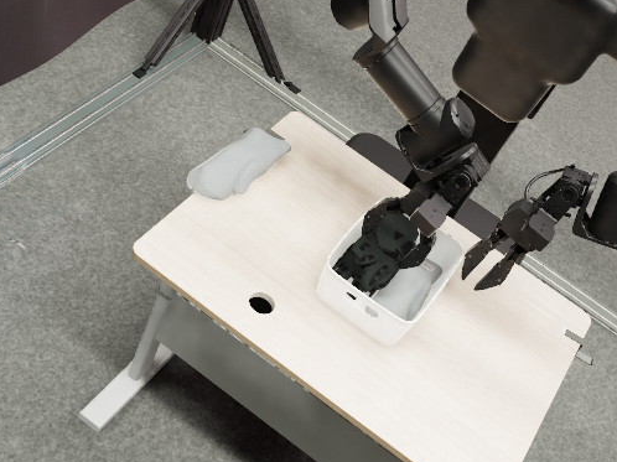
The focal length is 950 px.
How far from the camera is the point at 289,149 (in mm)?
1975

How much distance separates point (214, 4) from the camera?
121.39 inches

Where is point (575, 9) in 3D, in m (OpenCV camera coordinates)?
(0.464, -0.385, 1.650)

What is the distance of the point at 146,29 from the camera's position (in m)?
3.149

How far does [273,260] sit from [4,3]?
1.263m

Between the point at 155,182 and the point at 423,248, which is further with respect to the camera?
the point at 155,182

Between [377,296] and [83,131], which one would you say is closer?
[377,296]

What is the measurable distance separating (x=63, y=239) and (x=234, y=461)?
0.739 meters

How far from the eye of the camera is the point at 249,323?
66.75 inches

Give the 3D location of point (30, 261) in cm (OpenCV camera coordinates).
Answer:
(-70.1, 7.8, 239.0)

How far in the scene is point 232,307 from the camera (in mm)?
1706

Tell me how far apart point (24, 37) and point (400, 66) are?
5.028ft

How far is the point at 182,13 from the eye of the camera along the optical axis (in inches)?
117.37

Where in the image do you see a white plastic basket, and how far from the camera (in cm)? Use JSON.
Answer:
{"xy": [384, 323], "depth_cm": 172.5}

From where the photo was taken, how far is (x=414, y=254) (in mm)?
1769

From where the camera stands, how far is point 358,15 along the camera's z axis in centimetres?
157.1

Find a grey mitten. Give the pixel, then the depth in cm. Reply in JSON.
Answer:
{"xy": [244, 165], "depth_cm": 191.4}

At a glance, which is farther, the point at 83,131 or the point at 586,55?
the point at 83,131

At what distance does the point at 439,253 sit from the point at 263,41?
1.425 meters
